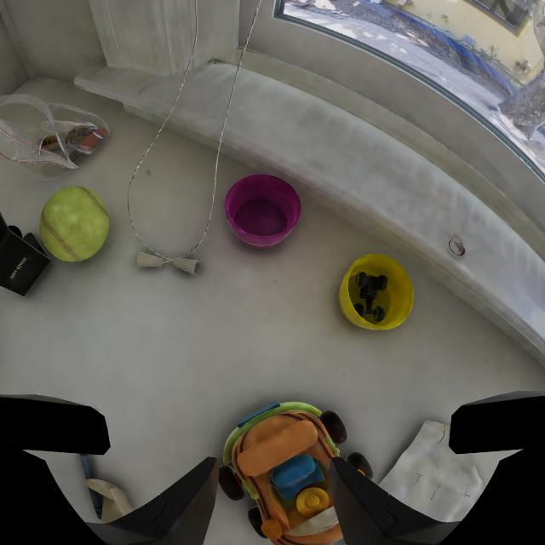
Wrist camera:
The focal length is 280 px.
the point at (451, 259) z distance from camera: 6.8 inches
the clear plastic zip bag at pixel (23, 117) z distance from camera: 7.9 inches
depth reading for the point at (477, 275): 6.7 inches
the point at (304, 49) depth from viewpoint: 7.0 inches
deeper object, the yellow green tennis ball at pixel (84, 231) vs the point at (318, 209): the point at (318, 209)
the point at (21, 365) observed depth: 6.9 inches
